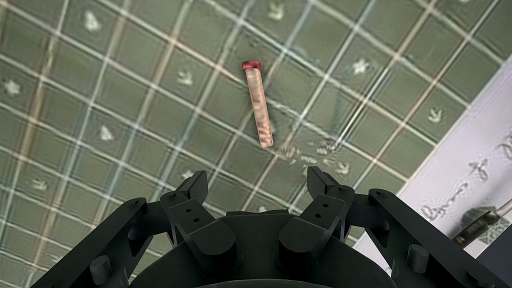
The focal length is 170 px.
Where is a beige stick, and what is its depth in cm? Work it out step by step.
Location: (253, 78)
Edge pixels: (250, 61), (264, 147)
Span in pixels = √((264 − 250)² + (147 − 61)²) = 87 px
Physical span ≈ 8.3 cm
Depth = focal length × physical span ÷ span in pixels = 170 × 8.3 ÷ 87 = 16.2 cm
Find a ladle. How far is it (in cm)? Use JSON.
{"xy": [486, 219], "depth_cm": 19.4}
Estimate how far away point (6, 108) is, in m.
0.182
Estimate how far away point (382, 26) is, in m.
0.166
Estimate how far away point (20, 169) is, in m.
0.197
